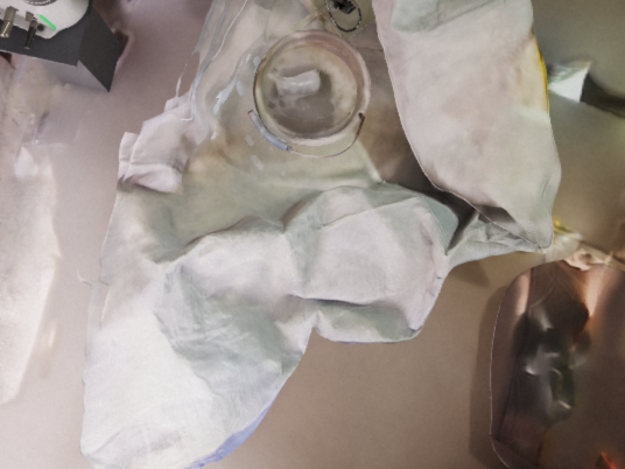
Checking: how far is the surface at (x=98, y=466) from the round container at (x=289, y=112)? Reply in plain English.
Going straight from the surface at (x=98, y=466) to the round container at (x=289, y=112) covers 0.96 metres.
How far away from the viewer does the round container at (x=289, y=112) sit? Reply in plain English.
The round container at (x=289, y=112) sits 2.17 metres from the camera.
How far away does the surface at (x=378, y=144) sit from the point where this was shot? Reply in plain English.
From the viewpoint of this photo, the surface at (x=378, y=144) is 2.31 metres away.
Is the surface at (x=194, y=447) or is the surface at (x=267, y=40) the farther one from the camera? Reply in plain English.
Of the surface at (x=194, y=447) and the surface at (x=267, y=40), the one farther from the camera is the surface at (x=267, y=40).
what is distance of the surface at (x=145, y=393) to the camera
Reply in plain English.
The distance between the lens and the surface at (x=145, y=393) is 2.04 metres.
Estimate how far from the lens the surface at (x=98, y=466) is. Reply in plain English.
In this image, the depth of the surface at (x=98, y=466) is roughly 2.03 metres.
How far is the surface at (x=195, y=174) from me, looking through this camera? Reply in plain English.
The depth of the surface at (x=195, y=174) is 2.22 metres.
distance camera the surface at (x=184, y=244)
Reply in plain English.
The distance from the camera to the surface at (x=184, y=244) is 2.08 metres.
